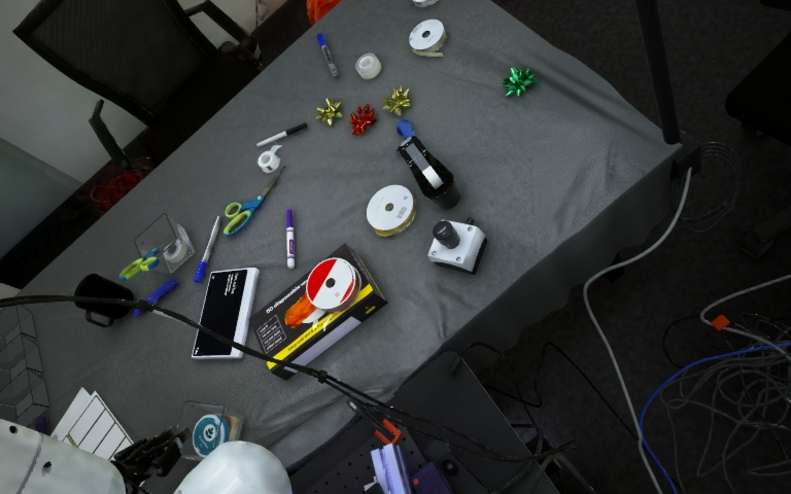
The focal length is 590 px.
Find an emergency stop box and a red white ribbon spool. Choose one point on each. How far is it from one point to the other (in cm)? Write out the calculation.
Emergency stop box: pixel (470, 240), depth ≈ 101.4 cm
Red white ribbon spool: pixel (335, 274), depth ≈ 107.1 cm
Gap across the image ≈ 24.4 cm
Depth gap = 107.1 - 101.4 = 5.7 cm
Straight-line distance = sqrt(gap across the image^2 + depth gap^2) = sqrt(24.4^2 + 5.7^2) = 25.1 cm
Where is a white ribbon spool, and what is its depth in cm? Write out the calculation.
Pixel: (392, 193)
Edges: (369, 224), (413, 196)
Size in the image = sqrt((413 - 369)^2 + (224 - 196)^2) = 52 px
Actual size ≈ 10.1 cm
Depth = focal length * actual size / size in the image = 590 * 10.1 / 52 = 114.6 cm
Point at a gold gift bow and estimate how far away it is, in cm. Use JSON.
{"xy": [398, 104], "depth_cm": 125.8}
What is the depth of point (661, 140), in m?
0.997
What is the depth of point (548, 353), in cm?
166.0
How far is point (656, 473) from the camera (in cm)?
143.2
